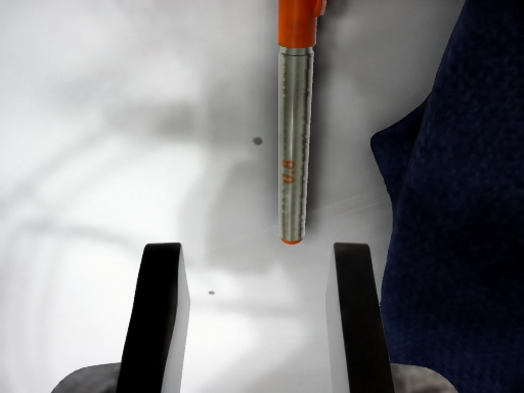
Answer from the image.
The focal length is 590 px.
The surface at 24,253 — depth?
about 239 millimetres
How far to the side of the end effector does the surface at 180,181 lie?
left by 30 millimetres
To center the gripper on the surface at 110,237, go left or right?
left
